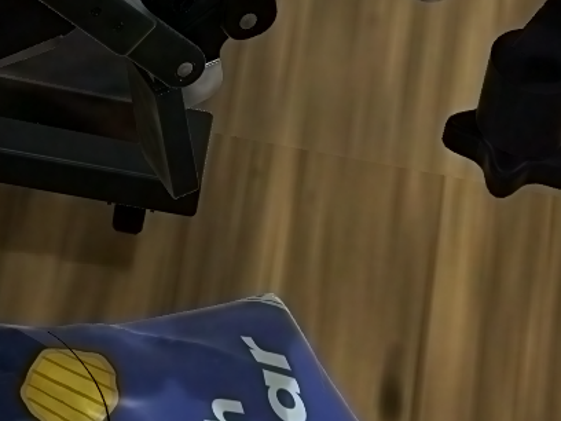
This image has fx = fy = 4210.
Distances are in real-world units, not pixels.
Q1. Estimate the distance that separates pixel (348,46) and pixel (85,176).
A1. 0.30 meters

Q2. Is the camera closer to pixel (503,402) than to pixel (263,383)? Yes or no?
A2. No

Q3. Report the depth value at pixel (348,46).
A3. 2.74 meters

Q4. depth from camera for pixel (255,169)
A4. 2.64 meters

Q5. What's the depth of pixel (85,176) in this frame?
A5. 2.49 meters

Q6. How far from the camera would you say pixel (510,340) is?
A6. 2.56 meters

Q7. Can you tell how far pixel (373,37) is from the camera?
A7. 2.75 meters

